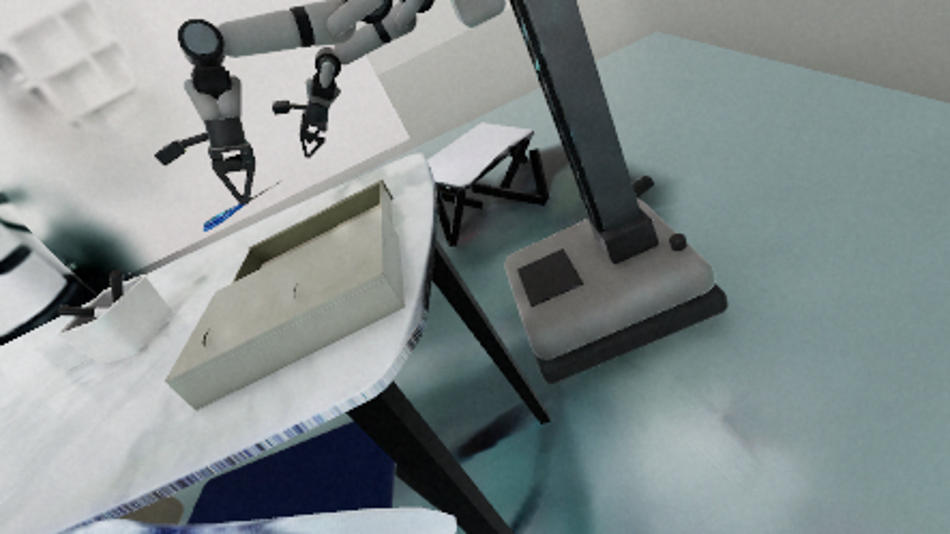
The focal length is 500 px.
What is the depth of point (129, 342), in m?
0.708
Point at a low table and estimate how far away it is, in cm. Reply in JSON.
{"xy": [472, 157], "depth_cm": 226.1}
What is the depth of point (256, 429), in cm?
44.1
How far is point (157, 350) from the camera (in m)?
0.695
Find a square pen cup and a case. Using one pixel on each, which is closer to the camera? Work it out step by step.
Square pen cup: pixel (121, 331), depth ≈ 69.9 cm
Case: pixel (342, 256), depth ≈ 55.8 cm
Comparison: 55.8 < 69.9
Answer: case
